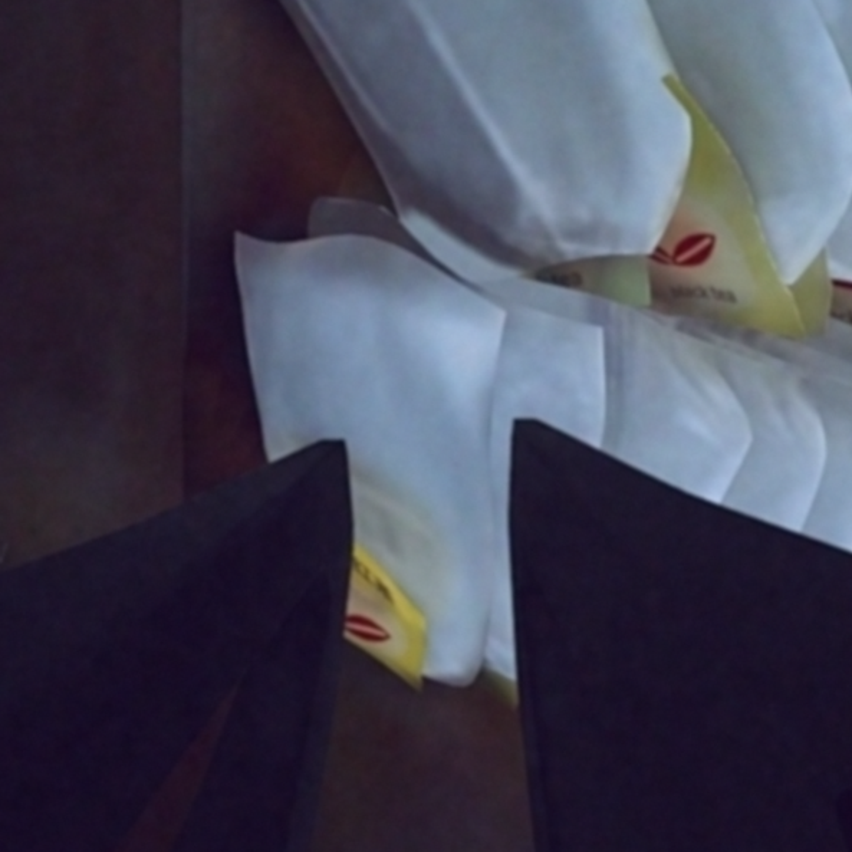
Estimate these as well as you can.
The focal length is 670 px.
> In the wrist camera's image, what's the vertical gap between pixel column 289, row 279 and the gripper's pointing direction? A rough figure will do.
2 centimetres up
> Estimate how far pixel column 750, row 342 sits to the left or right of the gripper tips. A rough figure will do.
4 centimetres right
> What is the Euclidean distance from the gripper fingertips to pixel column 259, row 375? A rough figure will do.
Approximately 3 centimetres
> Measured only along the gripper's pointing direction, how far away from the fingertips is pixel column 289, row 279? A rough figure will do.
Approximately 1 centimetre
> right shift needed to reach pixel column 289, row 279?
No
